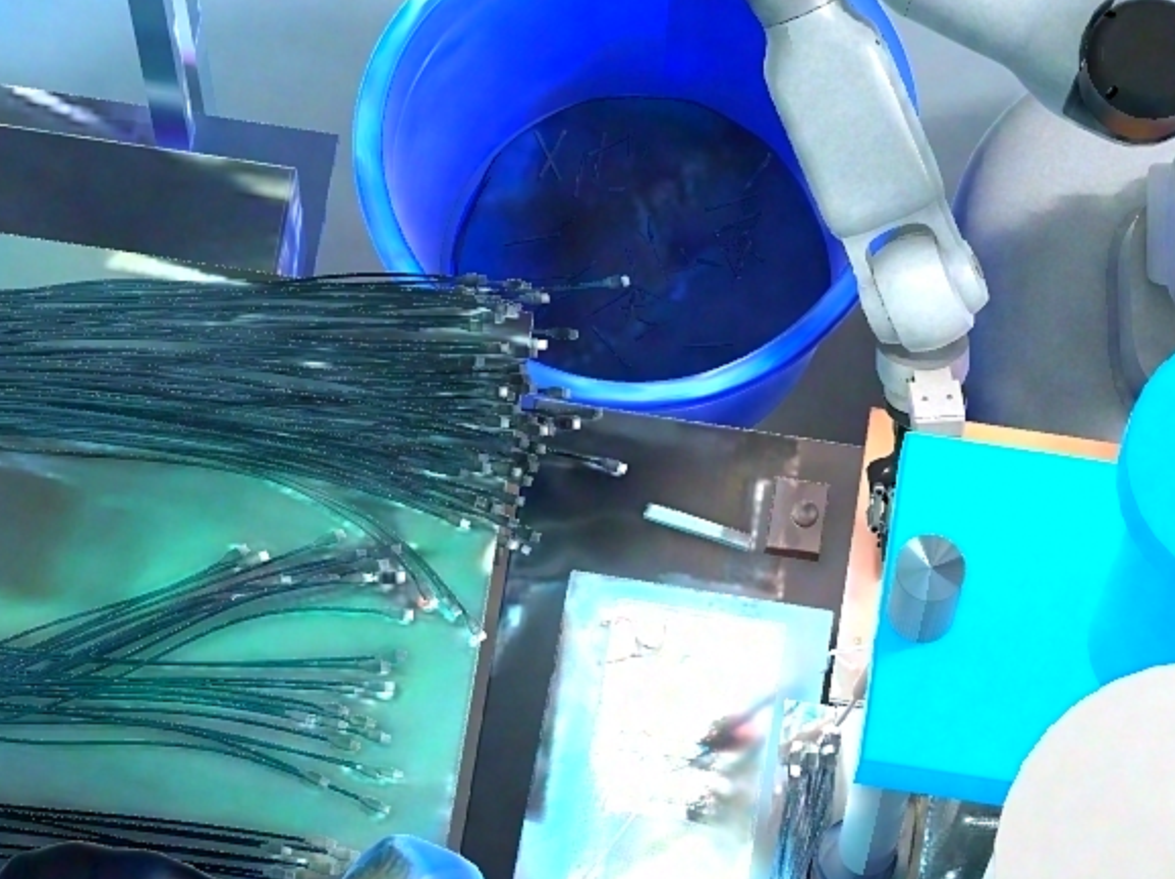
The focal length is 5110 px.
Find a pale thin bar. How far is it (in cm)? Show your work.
Location: (709, 530)
Opposite edges: (645, 509), (748, 543)
Apparent size = sqrt((748 - 645)^2 + (543 - 509)^2) = 108 px
Actual size: about 9.5 cm
Depth = focal length * actual size / apparent size = 5110 * 9.5 / 108 = 449.5 cm
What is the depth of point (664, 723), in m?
4.338
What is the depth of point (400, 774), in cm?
437.6
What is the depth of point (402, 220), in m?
4.859
